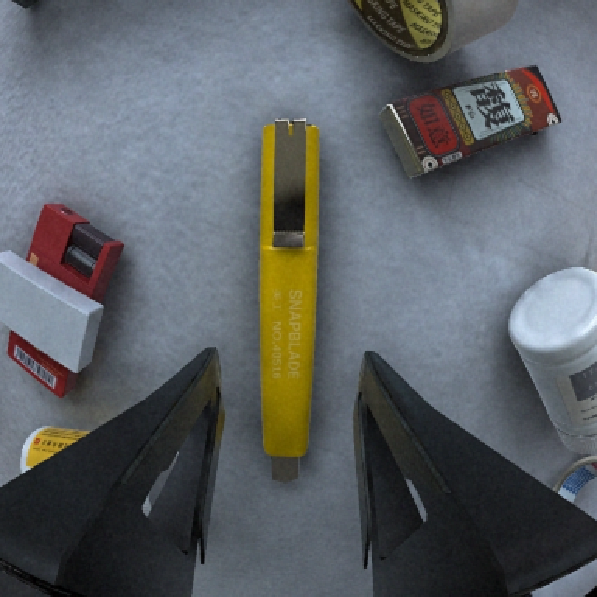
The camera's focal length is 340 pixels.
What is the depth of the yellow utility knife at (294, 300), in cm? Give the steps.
Real size: about 1.7 cm
Opposite edges: (260, 300), (315, 300)
Apparent size = 315 - 260 = 55 px
Distance = focal length * real size / apparent size = 340 * 1.7 / 55 = 10.5 cm
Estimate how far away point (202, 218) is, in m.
0.104
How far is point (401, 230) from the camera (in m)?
0.104
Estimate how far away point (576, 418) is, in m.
0.085
